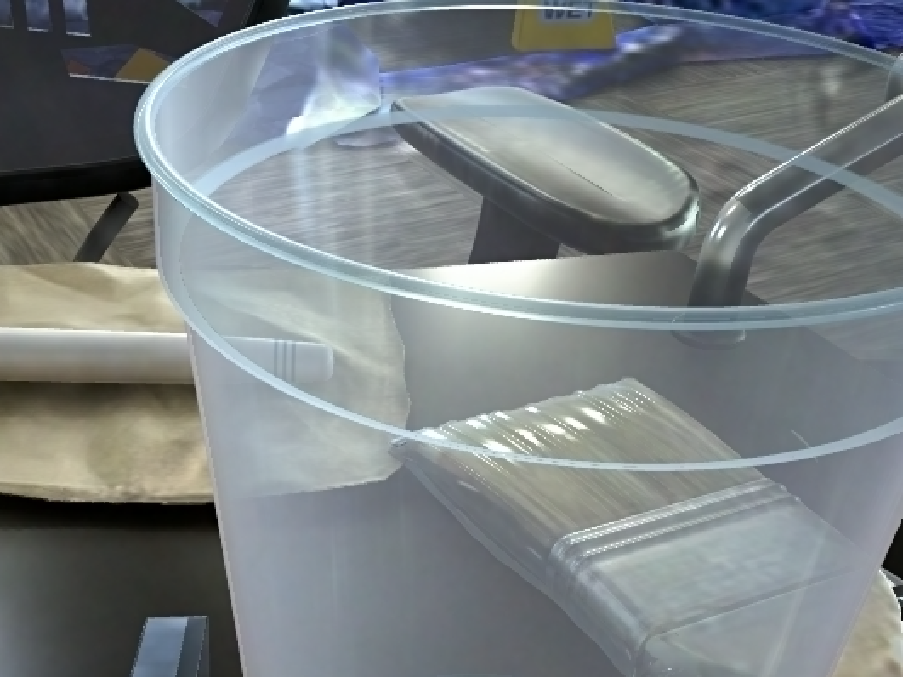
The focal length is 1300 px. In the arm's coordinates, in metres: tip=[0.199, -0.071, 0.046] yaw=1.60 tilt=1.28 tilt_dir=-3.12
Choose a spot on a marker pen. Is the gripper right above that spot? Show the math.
Marker pen: at (121, 358)
Spot straight below the gripper: below the image
Error right in the image ~ -0.070 m
Error up in the image ~ 0.126 m
Image right, in the arm's axes = (cos(yaw), sin(yaw)) = (cos(1.60), sin(1.60)) = (-0.029, 1.000)
Image up, in the arm's axes = (-sin(yaw), cos(yaw)) = (-1.000, -0.029)
Move = error right * image right + error up * image up = -0.070 * (-0.029, 1.000) + 0.126 * (-1.000, -0.029) = (-0.124, -0.074) m
New position = tip + move = (0.199, -0.071) + (-0.124, -0.074) = (0.075, -0.145) m
Length of the move = sqrt((-0.124)**2 + (-0.074)**2) = 0.144 m
Lined up (within 0.02 m)? 0.144 >= 0.02, so no
